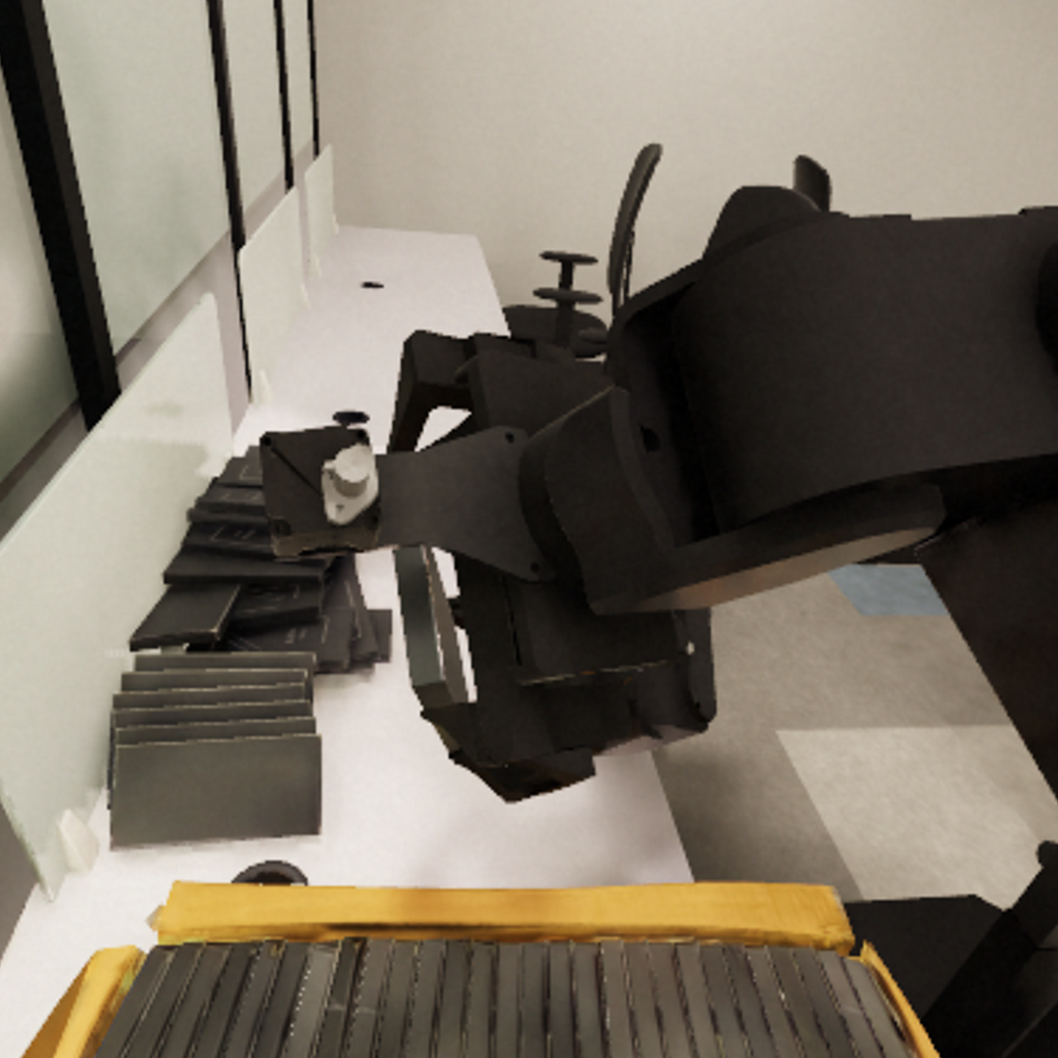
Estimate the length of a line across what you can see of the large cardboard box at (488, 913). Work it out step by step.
Actual size ~ 41.4 cm
Opposite edges: (155, 908), (848, 920)
Size in pixels = sqrt((848 - 155)**2 + (920 - 908)**2) = 693 px
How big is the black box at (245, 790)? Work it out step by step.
Actual size ~ 18.4 cm
Opposite edges: (113, 798), (321, 786)
Size in pixels = sqrt((321 - 113)**2 + (798 - 786)**2) = 208 px
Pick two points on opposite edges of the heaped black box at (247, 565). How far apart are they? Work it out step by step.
Actual size ~ 15.6 cm
Opposite edges: (167, 565), (299, 565)
Size in pixels = 299 - 167 = 132 px
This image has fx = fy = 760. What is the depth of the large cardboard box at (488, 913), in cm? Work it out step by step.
Depth = focal length * actual size / size in pixels = 760 * 41.4 / 693 = 45.4 cm
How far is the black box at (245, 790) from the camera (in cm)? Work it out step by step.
Depth = focal length * actual size / size in pixels = 760 * 18.4 / 208 = 67.2 cm
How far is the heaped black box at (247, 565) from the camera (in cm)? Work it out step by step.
Depth = focal length * actual size / size in pixels = 760 * 15.6 / 132 = 89.8 cm
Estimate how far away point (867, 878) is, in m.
1.575
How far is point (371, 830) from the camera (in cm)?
73.6
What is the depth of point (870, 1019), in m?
0.426
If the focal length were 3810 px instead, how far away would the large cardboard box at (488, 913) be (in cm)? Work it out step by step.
Depth = focal length * actual size / size in pixels = 3810 * 41.4 / 693 = 227.6 cm
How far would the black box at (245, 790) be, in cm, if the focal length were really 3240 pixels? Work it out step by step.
Depth = focal length * actual size / size in pixels = 3240 * 18.4 / 208 = 286.6 cm
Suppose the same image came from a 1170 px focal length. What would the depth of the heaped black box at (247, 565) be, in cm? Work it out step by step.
Depth = focal length * actual size / size in pixels = 1170 * 15.6 / 132 = 138.3 cm
